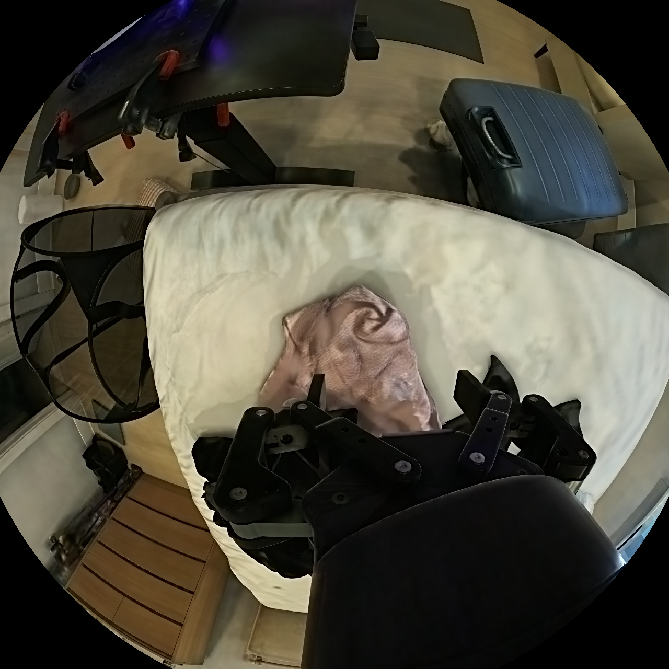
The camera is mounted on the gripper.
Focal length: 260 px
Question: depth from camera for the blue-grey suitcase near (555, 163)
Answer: Roughly 40.4 centimeters.

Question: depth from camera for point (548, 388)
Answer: Roughly 32.2 centimeters.

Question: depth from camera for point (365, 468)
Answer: Roughly 7.4 centimeters.

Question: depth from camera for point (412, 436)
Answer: Roughly 9.3 centimeters.

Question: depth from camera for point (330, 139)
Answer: Roughly 76.1 centimeters.

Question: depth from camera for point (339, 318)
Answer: Roughly 25.7 centimeters.

